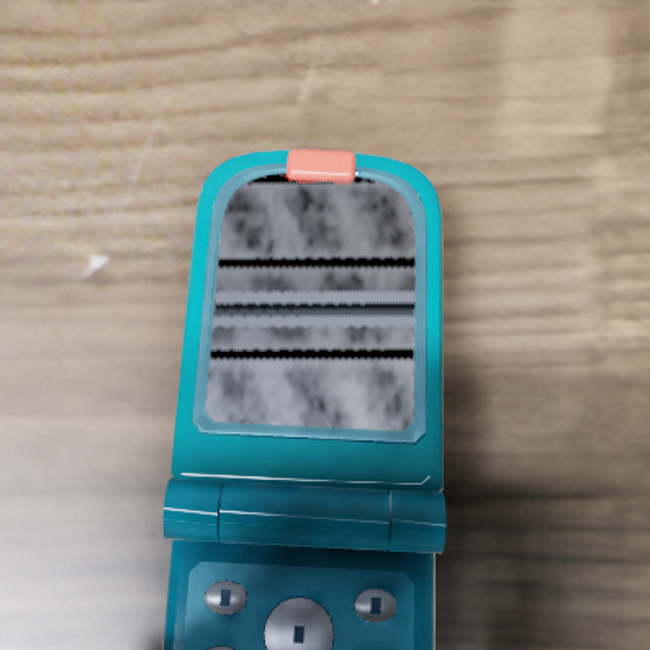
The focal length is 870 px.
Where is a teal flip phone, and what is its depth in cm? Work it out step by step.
Pixel: (292, 511)
Edges: (168, 479), (443, 489)
Apparent size = sqrt((443 - 168)**2 + (489 - 479)**2) = 275 px
True size ~ 5.0 cm
Depth = focal length * true size / apparent size = 870 * 5.0 / 275 = 15.8 cm
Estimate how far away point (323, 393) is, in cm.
16.3
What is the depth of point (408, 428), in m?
0.161
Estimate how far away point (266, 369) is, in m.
0.165
